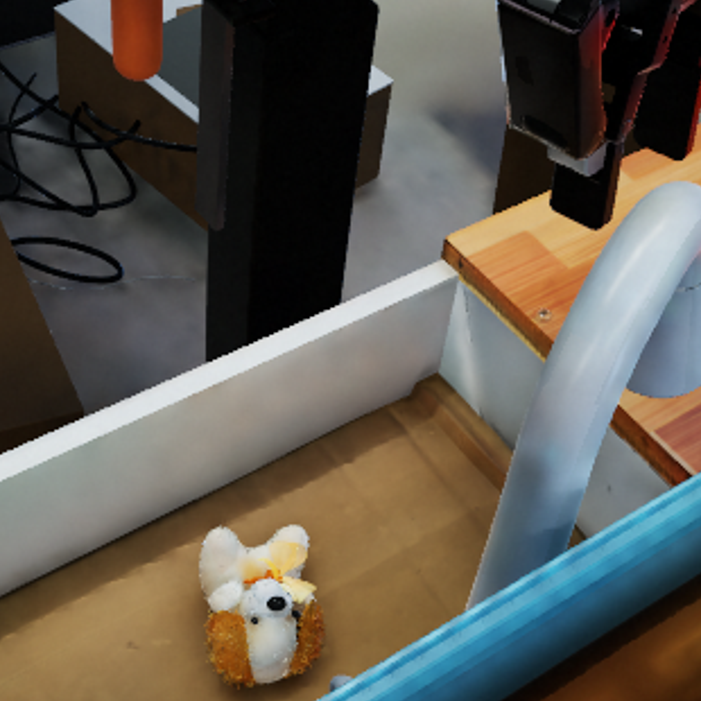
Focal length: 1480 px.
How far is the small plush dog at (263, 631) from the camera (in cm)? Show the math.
Actual span: about 5.7 cm
Edge pixels: (258, 547), (267, 682)
Span in the image = sqrt((267 - 258)^2 + (682 - 547)^2) = 135 px
Distance from the camera = focal length * actual span / span in the image = 1480 * 5.7 / 135 = 62.5 cm
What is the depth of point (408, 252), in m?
1.491
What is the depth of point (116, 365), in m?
1.336
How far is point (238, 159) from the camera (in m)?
0.876
